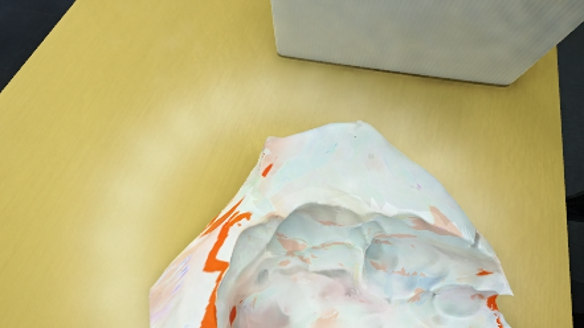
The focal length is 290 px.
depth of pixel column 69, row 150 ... 16.5 in
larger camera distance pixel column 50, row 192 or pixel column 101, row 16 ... Pixel column 101, row 16
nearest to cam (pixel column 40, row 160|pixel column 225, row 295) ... Pixel column 225, row 295
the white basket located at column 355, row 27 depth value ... 16.8 in
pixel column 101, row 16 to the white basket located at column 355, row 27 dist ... 20.9 in
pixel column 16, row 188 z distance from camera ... 15.2 in
